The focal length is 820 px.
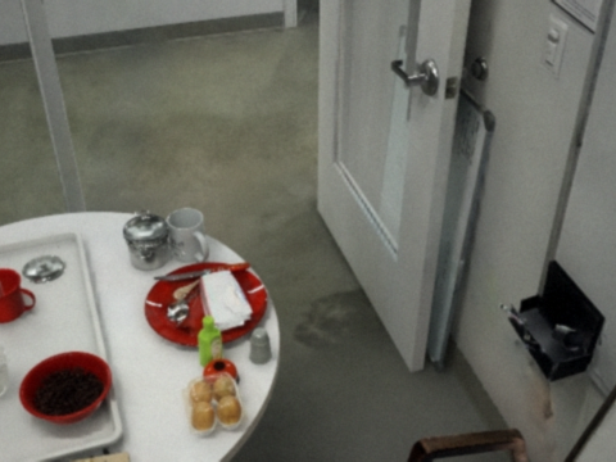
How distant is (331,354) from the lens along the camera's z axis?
2642 mm

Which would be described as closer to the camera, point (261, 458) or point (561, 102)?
point (561, 102)

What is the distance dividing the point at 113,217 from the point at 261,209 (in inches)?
51.47

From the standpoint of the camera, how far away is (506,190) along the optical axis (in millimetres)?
2053

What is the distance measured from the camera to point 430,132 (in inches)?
82.40

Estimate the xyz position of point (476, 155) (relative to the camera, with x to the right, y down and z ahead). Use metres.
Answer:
(0.443, -0.197, 2.143)

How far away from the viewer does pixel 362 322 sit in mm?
2760

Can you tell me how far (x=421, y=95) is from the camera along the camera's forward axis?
6.894 ft

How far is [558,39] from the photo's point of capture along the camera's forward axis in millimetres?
1703

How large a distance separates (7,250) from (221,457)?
2.538ft

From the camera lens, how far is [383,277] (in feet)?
8.684

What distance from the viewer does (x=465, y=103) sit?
216.5 centimetres

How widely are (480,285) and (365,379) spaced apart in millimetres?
510

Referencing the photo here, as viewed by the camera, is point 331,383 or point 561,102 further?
point 331,383

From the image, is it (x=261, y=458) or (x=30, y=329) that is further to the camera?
(x=261, y=458)

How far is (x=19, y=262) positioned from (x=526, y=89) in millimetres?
1220

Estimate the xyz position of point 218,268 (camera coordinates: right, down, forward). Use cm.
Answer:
(-19.6, 8.3, 179.4)
